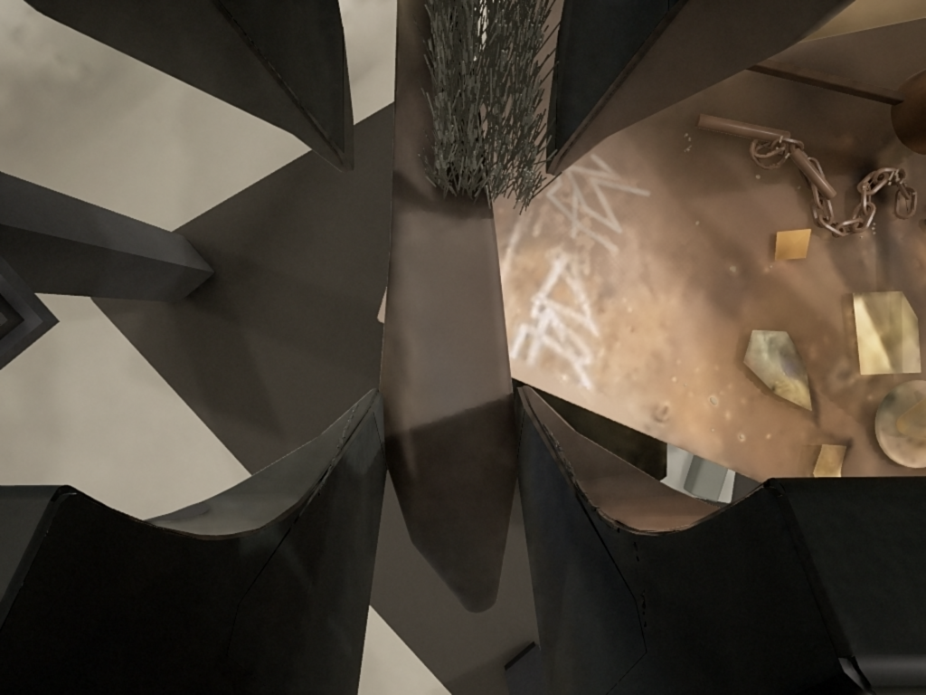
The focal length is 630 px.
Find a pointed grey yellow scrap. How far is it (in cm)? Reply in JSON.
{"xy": [791, 376], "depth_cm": 29.4}
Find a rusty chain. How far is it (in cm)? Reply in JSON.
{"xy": [703, 120], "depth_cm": 28.1}
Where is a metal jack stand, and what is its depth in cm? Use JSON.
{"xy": [910, 100], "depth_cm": 26.7}
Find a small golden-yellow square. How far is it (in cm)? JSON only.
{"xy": [798, 245], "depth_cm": 29.1}
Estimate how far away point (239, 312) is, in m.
0.718
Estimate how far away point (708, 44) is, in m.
0.076
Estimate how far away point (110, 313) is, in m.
0.708
